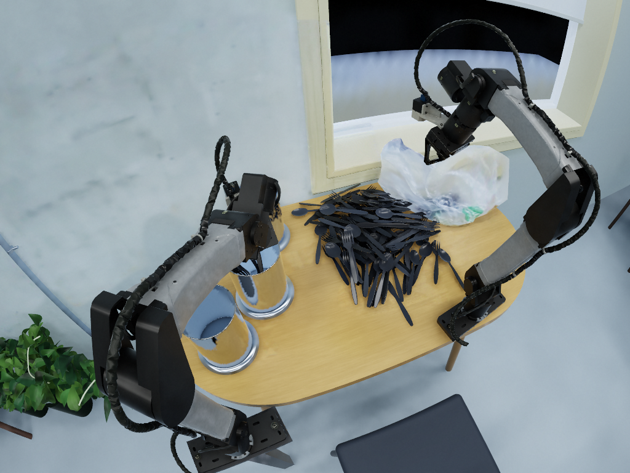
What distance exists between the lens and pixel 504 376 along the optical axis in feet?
4.14

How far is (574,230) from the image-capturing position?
1841 mm

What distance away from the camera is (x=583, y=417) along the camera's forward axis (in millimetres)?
1024

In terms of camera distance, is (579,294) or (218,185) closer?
(218,185)

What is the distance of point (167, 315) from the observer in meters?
0.25

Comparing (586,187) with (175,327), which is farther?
(586,187)

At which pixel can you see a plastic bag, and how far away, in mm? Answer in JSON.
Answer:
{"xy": [476, 190], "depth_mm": 915}

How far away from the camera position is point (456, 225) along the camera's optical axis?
929mm

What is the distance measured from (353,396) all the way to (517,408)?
78.5cm

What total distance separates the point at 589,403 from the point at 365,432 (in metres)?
1.18

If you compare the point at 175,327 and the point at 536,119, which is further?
the point at 536,119

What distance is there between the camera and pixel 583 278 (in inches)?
61.61

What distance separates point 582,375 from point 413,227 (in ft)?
4.53

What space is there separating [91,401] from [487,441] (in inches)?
75.54

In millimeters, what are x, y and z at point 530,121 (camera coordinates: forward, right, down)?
(395, 327, -174)

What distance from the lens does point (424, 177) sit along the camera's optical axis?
86.9 cm

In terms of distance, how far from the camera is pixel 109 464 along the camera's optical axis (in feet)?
3.42

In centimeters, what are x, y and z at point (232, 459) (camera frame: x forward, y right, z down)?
(51.7, -16.3, 43.8)
